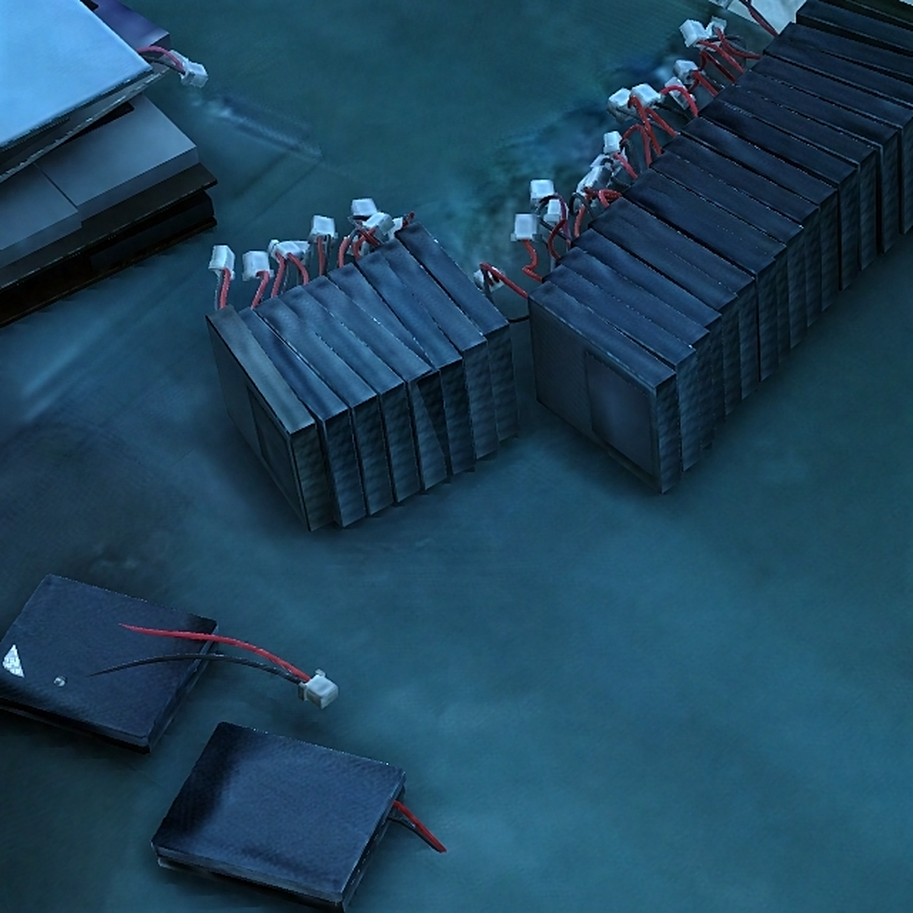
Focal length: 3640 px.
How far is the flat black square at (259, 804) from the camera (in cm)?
58.5
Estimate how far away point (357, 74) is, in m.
0.675
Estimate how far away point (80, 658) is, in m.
0.570
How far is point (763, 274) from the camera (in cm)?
59.2
